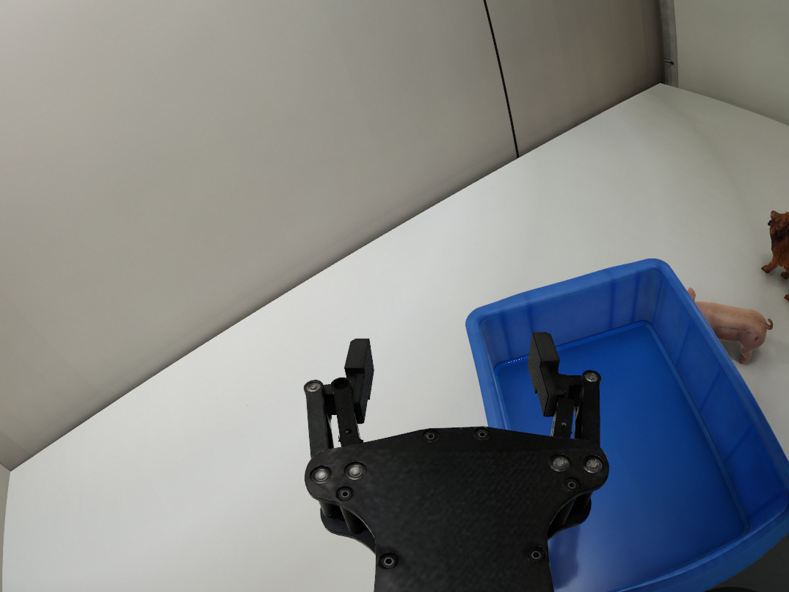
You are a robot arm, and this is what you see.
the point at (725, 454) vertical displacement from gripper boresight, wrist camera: Down: 11.6 centimeters.
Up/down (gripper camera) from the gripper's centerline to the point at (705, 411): Down.
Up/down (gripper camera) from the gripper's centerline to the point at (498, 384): Down.
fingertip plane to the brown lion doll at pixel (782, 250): 15.5 centimeters.
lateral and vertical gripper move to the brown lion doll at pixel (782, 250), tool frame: Right: 34.2 centimeters, down: 2.0 centimeters.
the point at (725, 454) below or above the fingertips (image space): Below.
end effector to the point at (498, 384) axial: 13.3 centimeters.
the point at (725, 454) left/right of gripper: Right.
